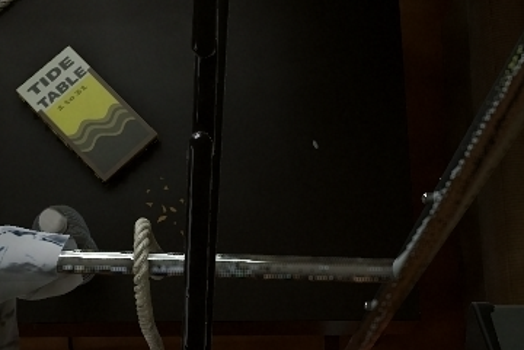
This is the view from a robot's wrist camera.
Operator: width of the book seen at (x=99, y=136)?
Robot: About 94 mm
Operator: Work out whether the book seen at (x=99, y=136) or the glossy black rod is the more distant one.
Robot: The book
Operator: How long is the book seen at (x=99, y=136) physically?
Robot: About 182 mm
Operator: Estimate how far the book seen at (x=99, y=136) lies from the glossy black rod seen at (x=198, y=204) in the physical scene.
Robot: About 1102 mm
